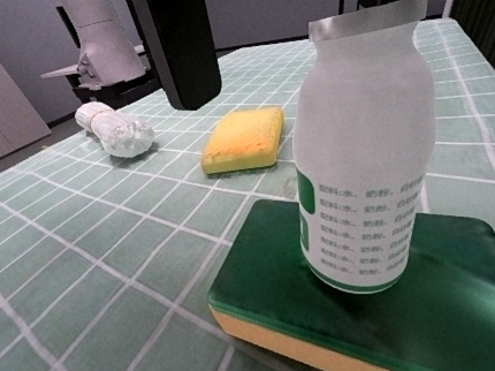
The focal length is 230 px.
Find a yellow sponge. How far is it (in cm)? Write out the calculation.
Pixel: (226, 151)
Edge pixels: (206, 145), (279, 137)
Size in pixels = √((279 - 206)² + (145 - 137)²) = 73 px
Actual size ≈ 7.0 cm
Depth = focal length × actual size / size in pixels = 230 × 7.0 / 73 = 22.1 cm
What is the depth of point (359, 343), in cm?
6.8
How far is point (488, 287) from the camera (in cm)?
7.4
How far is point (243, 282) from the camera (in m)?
0.093
